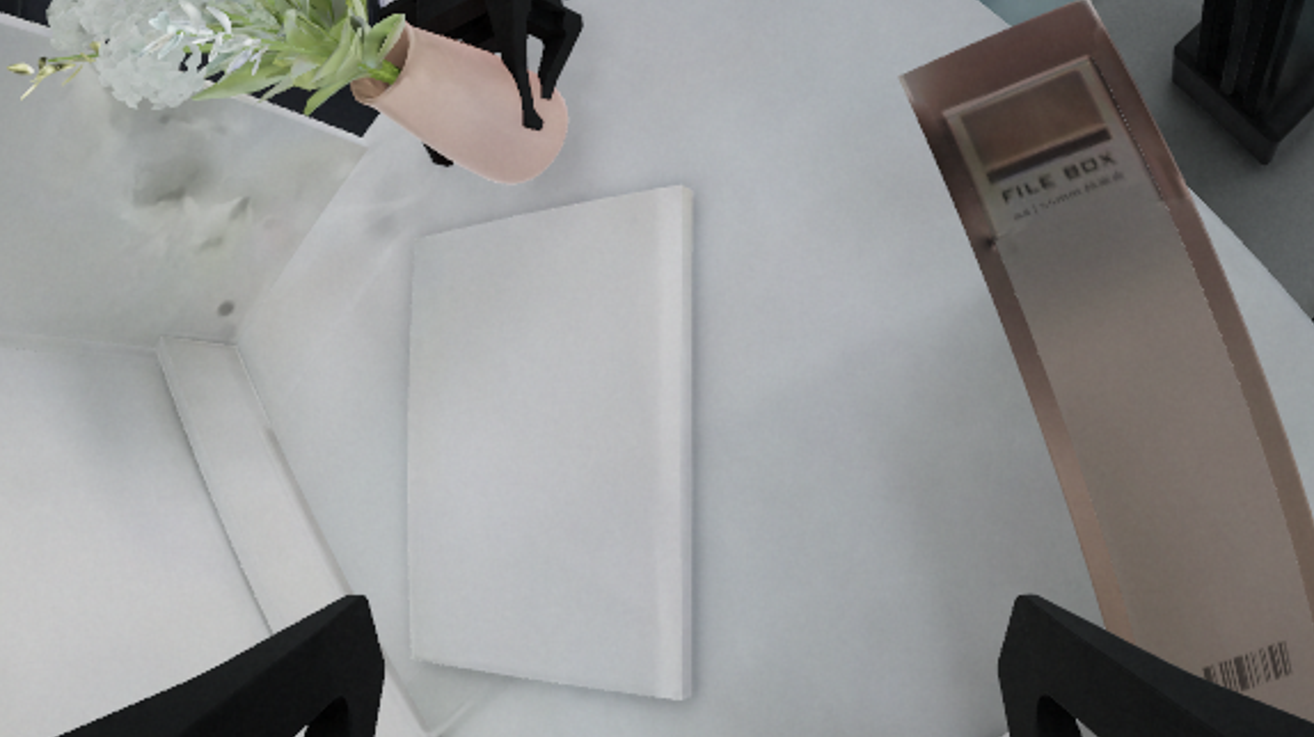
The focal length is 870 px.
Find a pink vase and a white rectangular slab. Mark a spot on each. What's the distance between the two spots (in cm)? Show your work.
Pink vase: pixel (481, 122), depth ≈ 41.0 cm
White rectangular slab: pixel (561, 490), depth ≈ 52.2 cm
Offset in the image plane ≈ 19.1 cm
Depth offset = 52.2 − 41.0 = 11.2 cm
Distance = √(offset in the image plane² + depth offset²) = √(19.1² + 11.2²) = 22.1 cm
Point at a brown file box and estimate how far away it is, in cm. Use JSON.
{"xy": [1152, 399], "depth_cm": 18.3}
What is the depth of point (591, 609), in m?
0.513
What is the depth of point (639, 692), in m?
0.498
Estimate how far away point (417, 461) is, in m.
0.576
